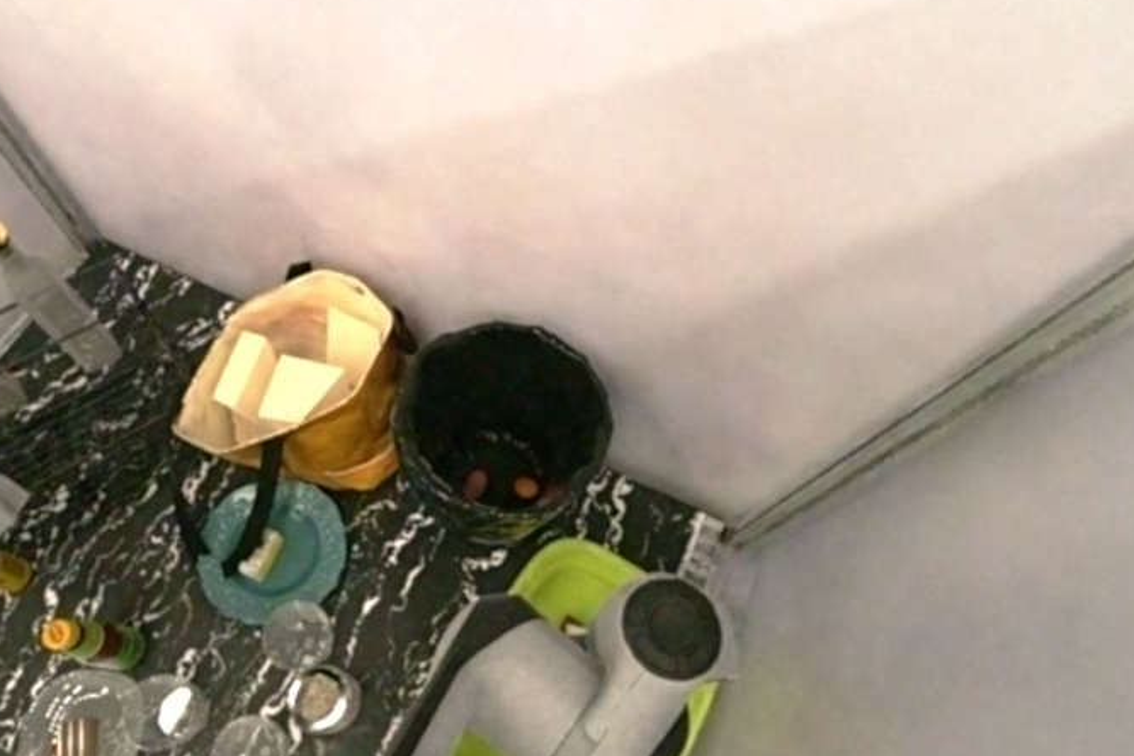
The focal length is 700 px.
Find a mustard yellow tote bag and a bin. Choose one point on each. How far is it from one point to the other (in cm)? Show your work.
Mustard yellow tote bag: pixel (325, 401), depth ≈ 94.1 cm
Bin: pixel (464, 386), depth ≈ 94.7 cm
Offset in the image plane ≈ 18.7 cm
Depth offset = 94.7 − 94.1 = 0.6 cm
Distance = √(offset in the image plane² + depth offset²) = √(18.7² + 0.6²) = 18.7 cm
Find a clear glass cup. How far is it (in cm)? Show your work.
Position in the image: (296, 636)
Edges: (261, 636), (332, 636)
Size in the image = 332 − 261 = 71 px
Physical size ≈ 9.0 cm
Distance = focal length × physical size ÷ size in the image = 700 × 9.0 ÷ 71 = 88.7 cm
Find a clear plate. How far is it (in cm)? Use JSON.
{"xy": [87, 685], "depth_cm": 92.2}
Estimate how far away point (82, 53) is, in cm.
80.5
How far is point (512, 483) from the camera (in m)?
1.060
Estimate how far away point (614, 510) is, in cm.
106.4
